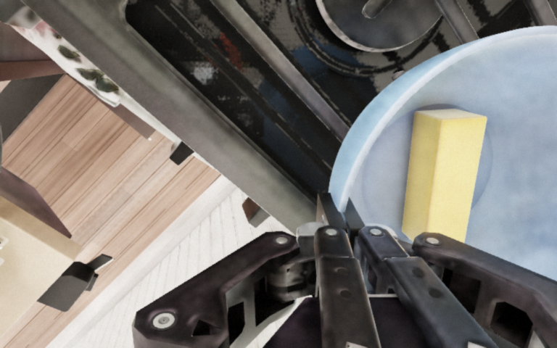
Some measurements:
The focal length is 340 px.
Which is closer to where the photo was taken from, the yellow block near (443, 181) or the spot at (52, 104)?

the yellow block near (443, 181)

Which has more distance from the camera: the spot at (340, 188) or the spot at (201, 130)?

the spot at (201, 130)

Tell me which of the spot at (543, 212) and the spot at (536, 68) sits nearer to the lens.

the spot at (536, 68)

Depth estimate for the stove near (169, 88), please. Roughly is fine.

20 cm

Please verify whether the lens is less than 70 cm from the spot at (22, 165). (Y/N)

N

